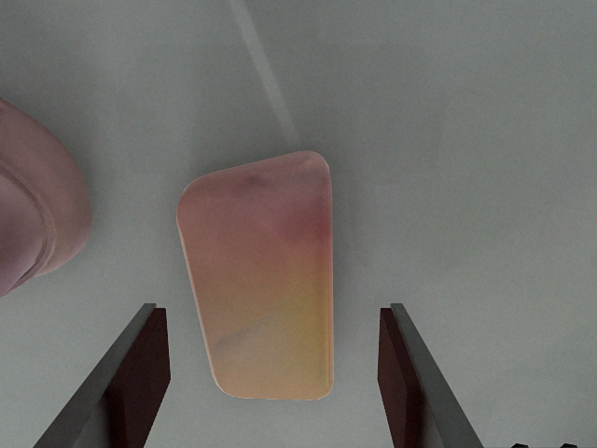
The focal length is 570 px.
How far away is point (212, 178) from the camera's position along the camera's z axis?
160mm

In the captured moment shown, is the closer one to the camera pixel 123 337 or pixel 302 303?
pixel 123 337

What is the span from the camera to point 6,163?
144 millimetres

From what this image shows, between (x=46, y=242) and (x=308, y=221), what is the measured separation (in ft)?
0.232

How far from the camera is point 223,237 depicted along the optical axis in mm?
160

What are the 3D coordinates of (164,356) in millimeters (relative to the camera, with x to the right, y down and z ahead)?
(-37, 37, 158)

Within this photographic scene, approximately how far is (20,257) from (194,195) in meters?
0.046

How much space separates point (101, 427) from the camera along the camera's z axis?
116mm

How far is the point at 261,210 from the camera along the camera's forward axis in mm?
156

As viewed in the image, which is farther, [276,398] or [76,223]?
[276,398]

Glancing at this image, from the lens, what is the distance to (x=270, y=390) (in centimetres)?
18.2

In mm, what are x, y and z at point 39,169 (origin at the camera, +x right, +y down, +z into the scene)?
(-69, -14, 151)

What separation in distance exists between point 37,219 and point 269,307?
0.221 ft

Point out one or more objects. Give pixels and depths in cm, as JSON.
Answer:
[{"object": "eraser", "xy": [282, 297], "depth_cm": 16.7}]

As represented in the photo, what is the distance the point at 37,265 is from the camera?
6.11 inches

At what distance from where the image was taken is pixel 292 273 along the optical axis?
164mm

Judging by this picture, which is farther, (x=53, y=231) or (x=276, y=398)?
(x=276, y=398)

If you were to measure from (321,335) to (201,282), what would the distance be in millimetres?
40
